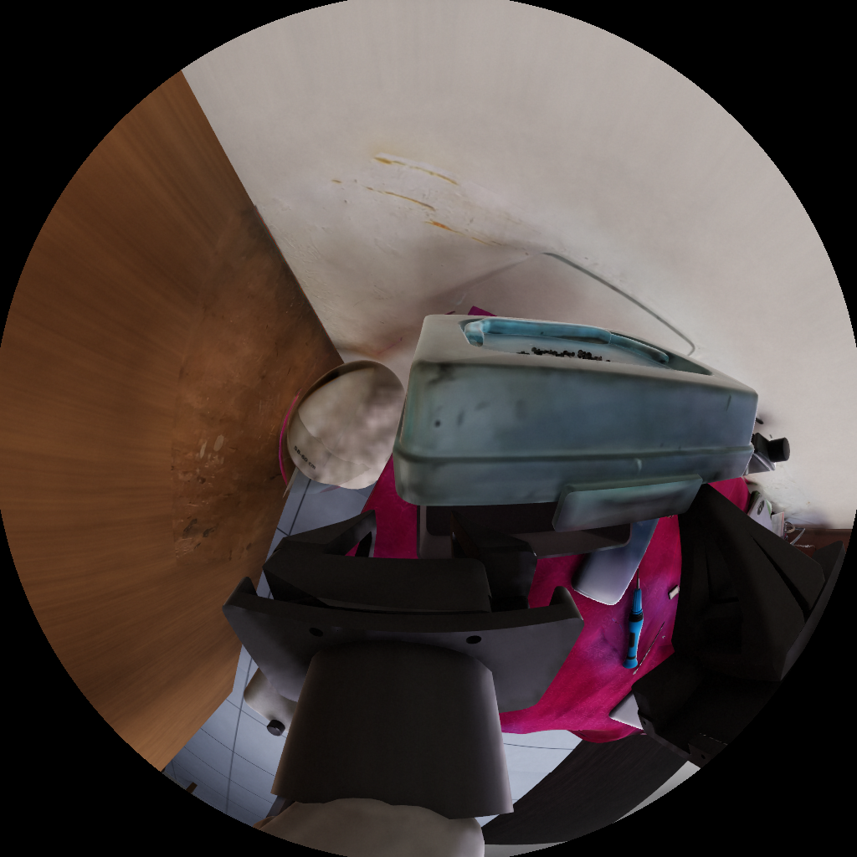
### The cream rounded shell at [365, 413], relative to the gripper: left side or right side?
Left.

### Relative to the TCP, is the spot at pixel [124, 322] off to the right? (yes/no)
No.

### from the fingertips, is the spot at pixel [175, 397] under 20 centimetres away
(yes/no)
No.

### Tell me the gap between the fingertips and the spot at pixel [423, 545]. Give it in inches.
Roughly 1.3 inches.

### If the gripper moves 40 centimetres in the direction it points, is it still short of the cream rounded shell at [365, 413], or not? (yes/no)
No.

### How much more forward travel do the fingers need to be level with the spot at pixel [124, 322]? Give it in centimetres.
Roughly 1.7 centimetres.

